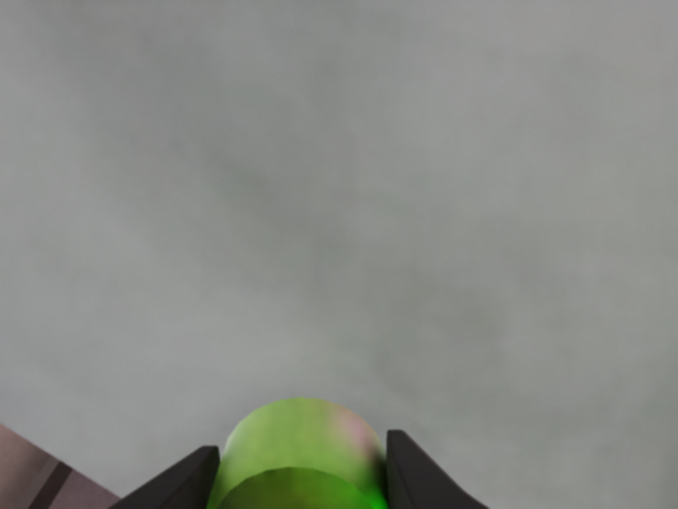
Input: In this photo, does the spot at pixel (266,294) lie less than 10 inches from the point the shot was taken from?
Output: Yes
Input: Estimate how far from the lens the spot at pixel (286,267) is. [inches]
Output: 5.5
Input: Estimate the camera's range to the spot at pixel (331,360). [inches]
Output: 5.8
